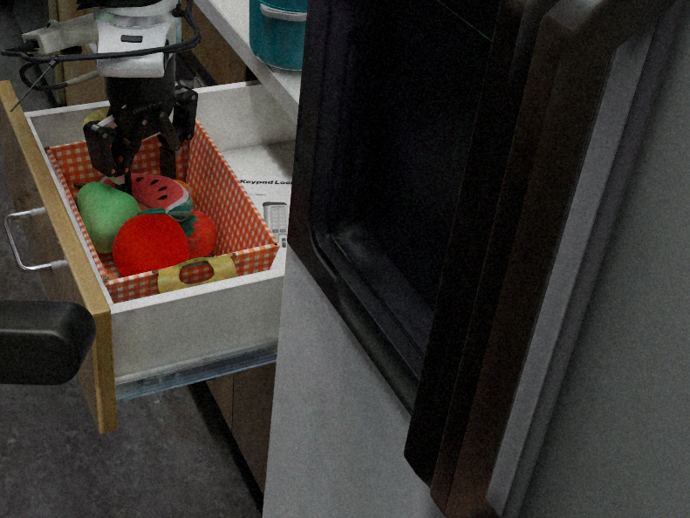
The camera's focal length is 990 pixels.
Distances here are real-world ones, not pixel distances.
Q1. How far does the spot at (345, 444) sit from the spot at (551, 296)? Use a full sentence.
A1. Going straight from the spot at (551, 296) to the spot at (345, 444) covers 33.8 cm.

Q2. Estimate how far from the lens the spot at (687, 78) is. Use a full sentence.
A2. From the lens, the spot at (687, 78) is about 38.0 cm away.

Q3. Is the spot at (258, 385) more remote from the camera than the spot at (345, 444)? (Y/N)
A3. Y

